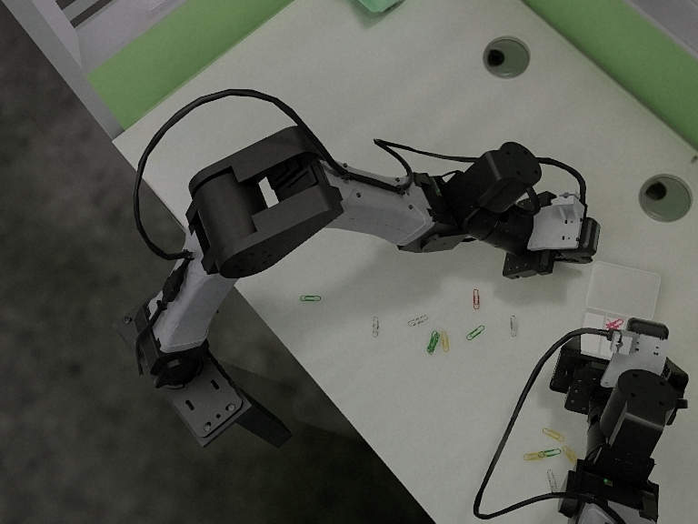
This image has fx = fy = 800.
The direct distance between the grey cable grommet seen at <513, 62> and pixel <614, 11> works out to 0.163 m.
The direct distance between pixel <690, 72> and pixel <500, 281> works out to 0.350 m.
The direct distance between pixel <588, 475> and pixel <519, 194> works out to 0.303 m.
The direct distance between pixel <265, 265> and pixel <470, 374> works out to 0.383 m.
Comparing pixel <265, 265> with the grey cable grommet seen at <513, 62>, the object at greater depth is the grey cable grommet seen at <513, 62>.
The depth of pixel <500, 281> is 1.049 m.
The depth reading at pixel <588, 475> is 0.766 m.
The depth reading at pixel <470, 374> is 1.013 m.
